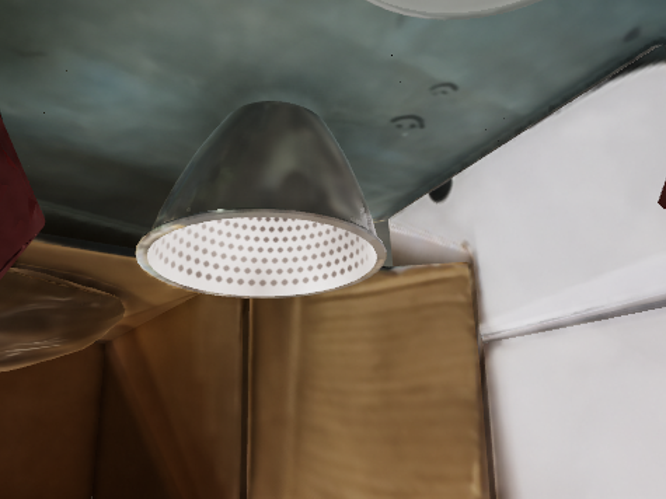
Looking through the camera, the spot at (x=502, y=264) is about 20 cm away.
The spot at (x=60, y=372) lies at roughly 49 cm from the camera.
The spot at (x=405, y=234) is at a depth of 26 cm.
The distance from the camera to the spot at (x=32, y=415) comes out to 47 cm.
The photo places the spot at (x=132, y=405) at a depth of 44 cm.
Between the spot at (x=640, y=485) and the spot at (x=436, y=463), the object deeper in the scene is the spot at (x=436, y=463).
